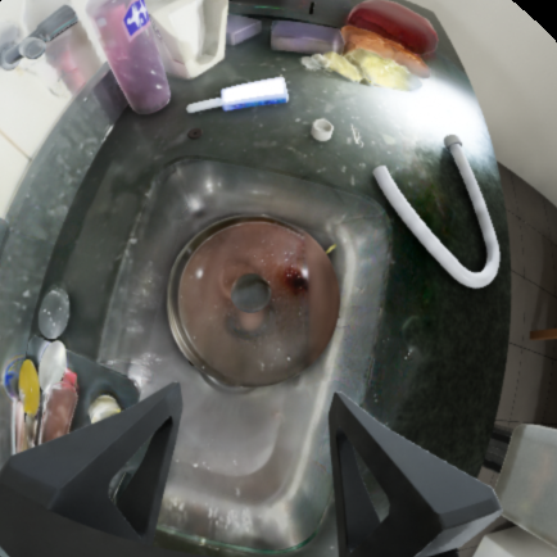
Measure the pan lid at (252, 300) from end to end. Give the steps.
Physical span ≈ 22.9 cm
Endpoints: (165, 300), (340, 300)
Span in the image = 340 - 165 = 175 px
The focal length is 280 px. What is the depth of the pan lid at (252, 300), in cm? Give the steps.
Depth = focal length * physical span / span in the image = 280 * 22.9 / 175 = 36.6 cm
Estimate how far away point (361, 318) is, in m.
0.31
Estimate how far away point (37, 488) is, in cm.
3.5
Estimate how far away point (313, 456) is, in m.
0.33
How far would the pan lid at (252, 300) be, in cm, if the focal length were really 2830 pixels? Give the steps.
Depth = focal length * physical span / span in the image = 2830 * 22.9 / 175 = 370.3 cm
